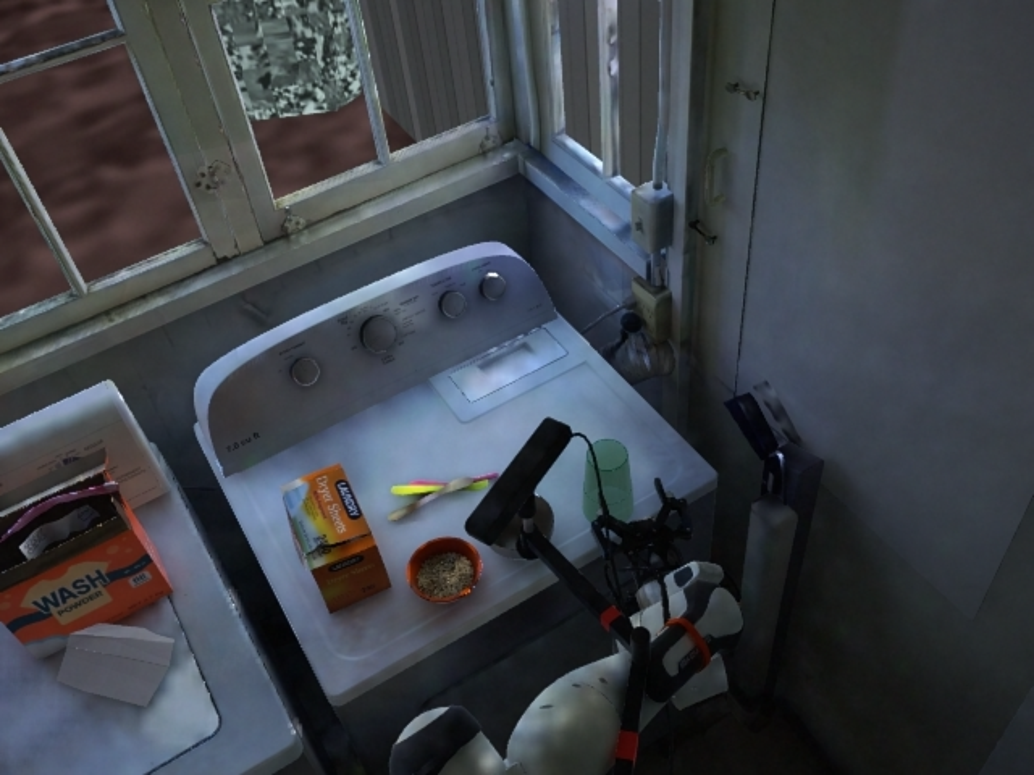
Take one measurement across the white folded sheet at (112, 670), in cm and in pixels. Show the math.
Real span ≈ 10.9 cm
Edge pixels: (106, 696), (124, 626)
Apparent span = √((124 - 106)² + (696 - 626)²) = 72 px
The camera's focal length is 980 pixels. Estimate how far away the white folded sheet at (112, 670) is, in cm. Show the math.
Distance = focal length · real span / apparent span = 980 · 10.9 / 72 = 148.4 cm
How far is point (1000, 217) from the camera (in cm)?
111.8
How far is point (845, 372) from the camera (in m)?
1.501
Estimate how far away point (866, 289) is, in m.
1.374
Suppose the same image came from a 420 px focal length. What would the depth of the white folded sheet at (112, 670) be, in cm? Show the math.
Distance = focal length · real span / apparent span = 420 · 10.9 / 72 = 63.6 cm
